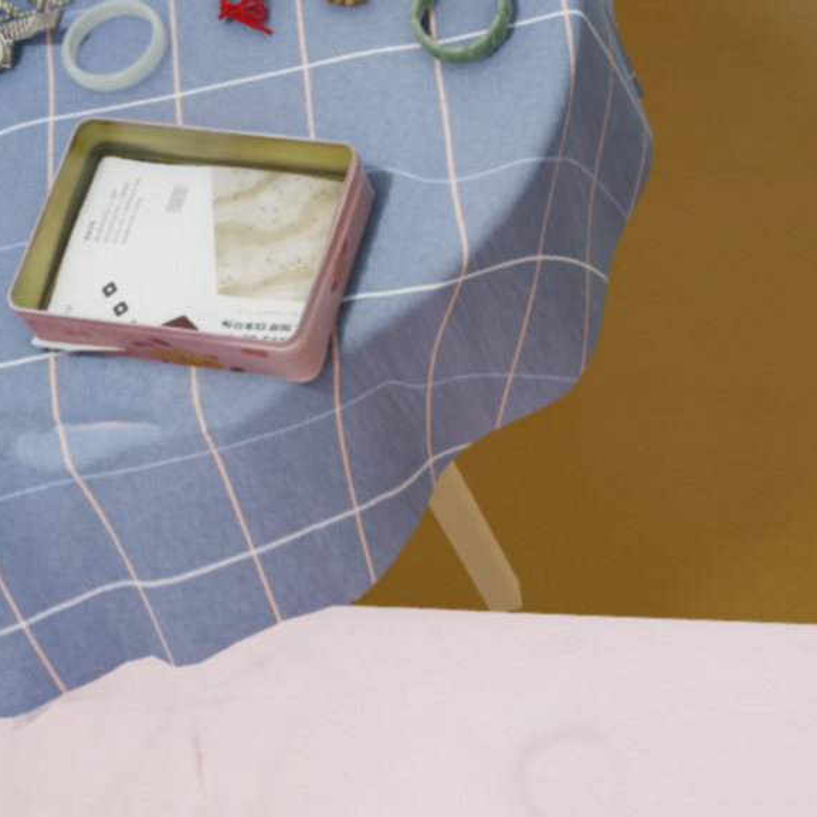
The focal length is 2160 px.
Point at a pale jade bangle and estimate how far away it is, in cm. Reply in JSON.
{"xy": [129, 75], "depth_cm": 149.4}
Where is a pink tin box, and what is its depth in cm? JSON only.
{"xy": [342, 243], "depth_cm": 138.2}
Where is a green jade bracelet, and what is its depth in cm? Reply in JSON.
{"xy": [451, 53], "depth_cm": 145.0}
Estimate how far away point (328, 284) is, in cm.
136.7
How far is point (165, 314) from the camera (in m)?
1.41
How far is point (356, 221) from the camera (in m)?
1.40
